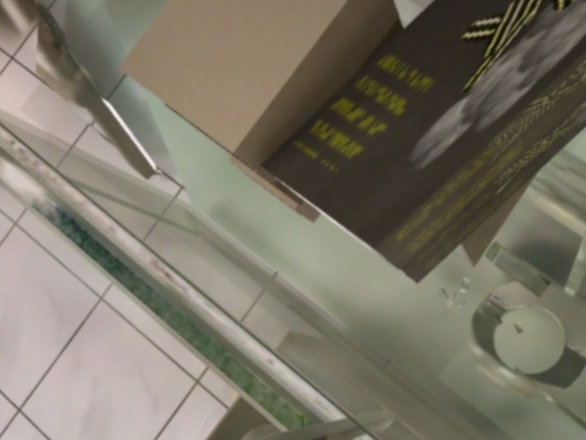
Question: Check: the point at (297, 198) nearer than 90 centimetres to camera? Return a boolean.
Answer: True

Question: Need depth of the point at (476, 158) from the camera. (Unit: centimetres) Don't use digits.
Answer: Twenty-eight centimetres

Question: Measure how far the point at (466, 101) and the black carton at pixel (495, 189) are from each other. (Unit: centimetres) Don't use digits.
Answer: Seven centimetres

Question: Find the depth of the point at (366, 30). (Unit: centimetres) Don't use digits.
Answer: Thirty-two centimetres

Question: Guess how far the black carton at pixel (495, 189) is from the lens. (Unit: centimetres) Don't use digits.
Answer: Thirty-four centimetres

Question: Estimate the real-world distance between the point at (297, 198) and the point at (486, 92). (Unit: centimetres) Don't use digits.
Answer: Thirteen centimetres

